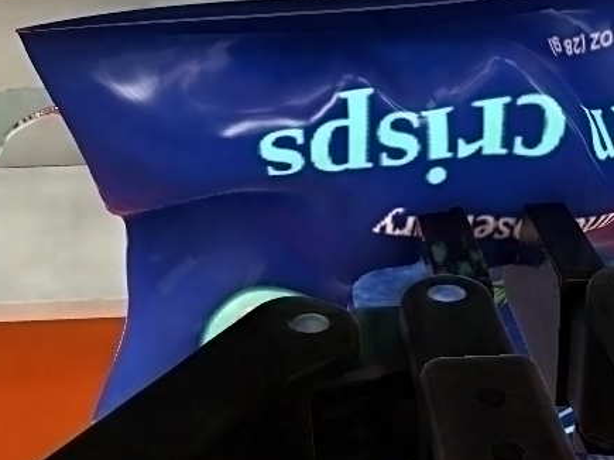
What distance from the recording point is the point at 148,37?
5.89 inches

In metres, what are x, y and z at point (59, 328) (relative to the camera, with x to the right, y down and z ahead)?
(-0.135, 0.053, 0.542)

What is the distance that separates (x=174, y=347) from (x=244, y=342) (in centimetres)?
7.6

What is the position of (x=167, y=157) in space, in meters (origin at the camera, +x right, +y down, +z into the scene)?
(-0.022, -0.011, 0.154)

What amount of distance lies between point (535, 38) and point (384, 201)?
0.117 ft

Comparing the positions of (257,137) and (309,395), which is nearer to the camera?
(309,395)

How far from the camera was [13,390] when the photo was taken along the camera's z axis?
515mm

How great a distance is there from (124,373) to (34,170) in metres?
0.425

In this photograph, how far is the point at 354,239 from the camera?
0.161 meters

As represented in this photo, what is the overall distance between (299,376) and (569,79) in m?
0.074

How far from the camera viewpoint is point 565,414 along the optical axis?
22.3 centimetres

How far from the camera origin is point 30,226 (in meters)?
0.568

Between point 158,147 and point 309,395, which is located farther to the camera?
point 158,147

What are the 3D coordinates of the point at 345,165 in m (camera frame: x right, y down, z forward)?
(0.006, -0.010, 0.150)

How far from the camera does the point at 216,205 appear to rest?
17.8 centimetres

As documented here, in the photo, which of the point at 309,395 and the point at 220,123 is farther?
the point at 220,123

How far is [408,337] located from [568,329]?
0.030 m

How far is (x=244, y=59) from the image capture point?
15.0 centimetres

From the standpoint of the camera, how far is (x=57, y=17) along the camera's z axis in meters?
0.520

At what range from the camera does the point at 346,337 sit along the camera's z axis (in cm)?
11.7

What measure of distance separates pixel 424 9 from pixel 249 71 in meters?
0.029
